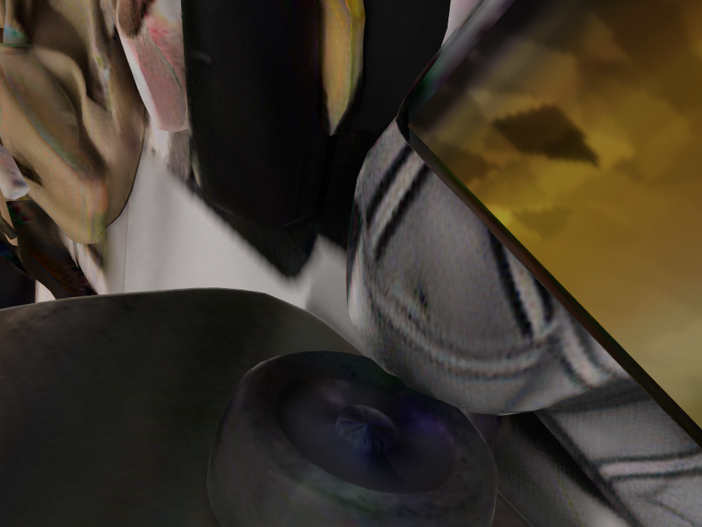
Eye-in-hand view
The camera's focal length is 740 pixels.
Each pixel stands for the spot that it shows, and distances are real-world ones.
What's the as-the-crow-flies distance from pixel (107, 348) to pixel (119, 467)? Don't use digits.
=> Fifty-two millimetres.
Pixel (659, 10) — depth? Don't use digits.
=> One hundred thirteen millimetres.
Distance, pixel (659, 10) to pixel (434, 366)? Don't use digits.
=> Ninety-one millimetres.
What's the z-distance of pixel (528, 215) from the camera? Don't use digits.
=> One hundred thirty-eight millimetres.
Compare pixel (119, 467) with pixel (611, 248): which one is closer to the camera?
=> Pixel (611, 248).
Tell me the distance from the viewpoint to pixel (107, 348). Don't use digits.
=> Two hundred forty-five millimetres.
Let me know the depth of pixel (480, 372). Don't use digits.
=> One hundred sixty-six millimetres.
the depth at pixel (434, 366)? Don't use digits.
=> One hundred seventy-three millimetres.
